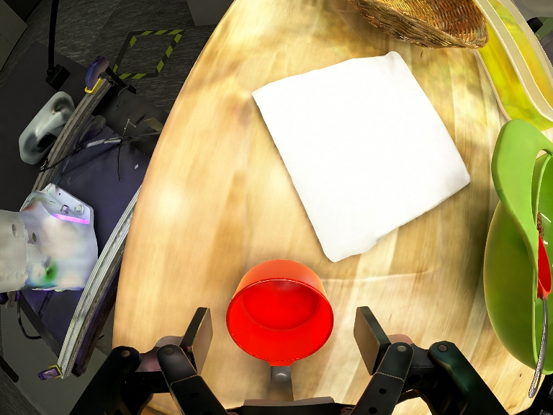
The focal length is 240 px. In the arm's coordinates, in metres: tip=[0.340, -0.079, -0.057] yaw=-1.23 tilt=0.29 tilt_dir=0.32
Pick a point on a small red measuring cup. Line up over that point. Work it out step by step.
Small red measuring cup: at (271, 305)
Where the gripper would land: (282, 305)
Error right in the image ≈ -0.007 m
Error up in the image ≈ 0.000 m
Image right, in the arm's axes = (cos(yaw), sin(yaw)) = (cos(-1.23), sin(-1.23)) = (0.334, -0.942)
Image up, in the arm's axes = (-sin(yaw), cos(yaw)) = (0.942, 0.334)
Move = error right * image right + error up * image up = -0.007 * (0.334, -0.942) + 0.000 * (0.942, 0.334) = (-0.002, 0.007) m
Target = tip + move = (0.340, -0.079) + (-0.002, 0.007) = (0.338, -0.072) m
Length of the move = sqrt((-0.002)^2 + 0.007^2) = 0.007 m
Lined up to begin with (within 0.02 m)? 0.007 < 0.02, so yes
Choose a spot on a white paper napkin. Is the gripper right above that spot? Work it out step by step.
White paper napkin: at (345, 177)
Where the gripper would land: (282, 305)
Error right in the image ≈ 0.048 m
Error up in the image ≈ 0.090 m
Image right, in the arm's axes = (cos(yaw), sin(yaw)) = (cos(-1.23), sin(-1.23)) = (0.334, -0.942)
Image up, in the arm's axes = (-sin(yaw), cos(yaw)) = (0.942, 0.334)
Move = error right * image right + error up * image up = 0.048 * (0.334, -0.942) + 0.090 * (0.942, 0.334) = (0.101, -0.015) m
Target = tip + move = (0.340, -0.079) + (0.101, -0.015) = (0.441, -0.094) m
Length of the move = sqrt(0.101^2 + (-0.015)^2) = 0.102 m
Lined up (within 0.02 m)? 0.102 >= 0.02, so no
